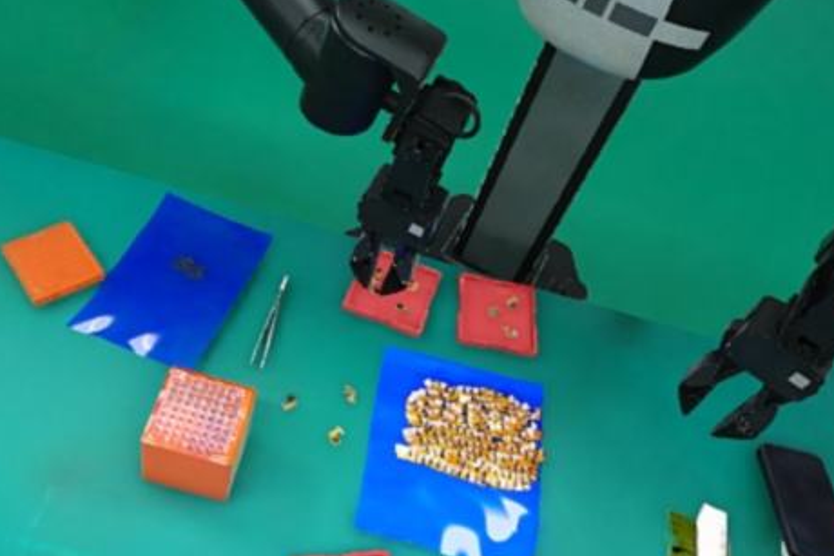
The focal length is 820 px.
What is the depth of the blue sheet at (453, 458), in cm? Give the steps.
True size ≈ 19.2 cm
Edge pixels: (368, 443), (540, 474)
Size in pixels = sqrt((540 - 368)^2 + (474 - 443)^2) = 175 px
Distance = focal length * true size / size in pixels = 820 * 19.2 / 175 = 90.0 cm
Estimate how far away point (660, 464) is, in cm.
93.7
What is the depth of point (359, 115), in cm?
75.3
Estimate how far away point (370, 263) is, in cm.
92.1
